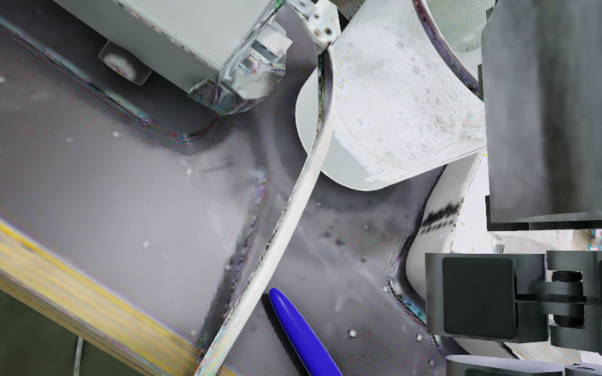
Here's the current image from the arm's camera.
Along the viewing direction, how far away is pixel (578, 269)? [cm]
13.1

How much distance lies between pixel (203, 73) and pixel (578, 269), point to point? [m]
0.164

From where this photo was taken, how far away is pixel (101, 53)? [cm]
24.4

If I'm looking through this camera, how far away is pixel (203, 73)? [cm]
22.7

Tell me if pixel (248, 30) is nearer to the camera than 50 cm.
yep

